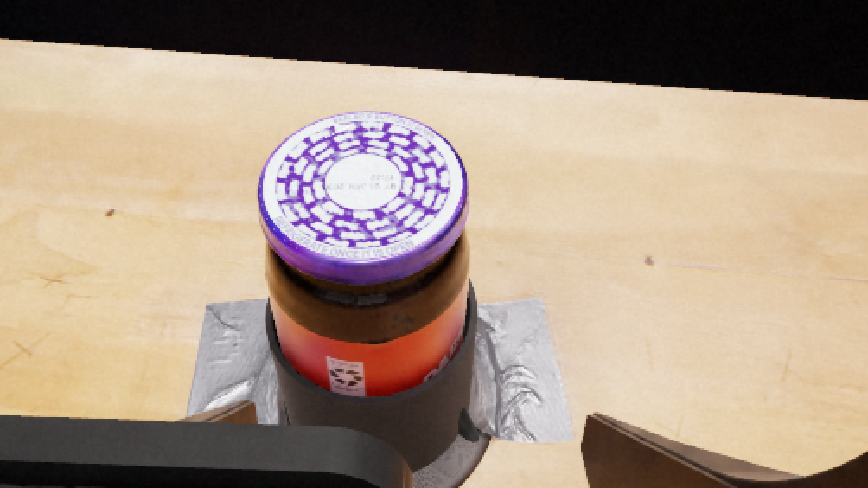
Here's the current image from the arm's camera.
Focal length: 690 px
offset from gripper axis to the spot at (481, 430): Right 1.0 inches and down 4.4 inches.
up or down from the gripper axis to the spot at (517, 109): Down.
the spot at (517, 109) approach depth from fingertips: 11.7 inches.
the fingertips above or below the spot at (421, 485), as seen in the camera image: Above.
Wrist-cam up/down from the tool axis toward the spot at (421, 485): Down.
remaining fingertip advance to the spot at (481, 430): 3.6 inches.
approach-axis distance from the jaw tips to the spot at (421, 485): 2.7 inches.
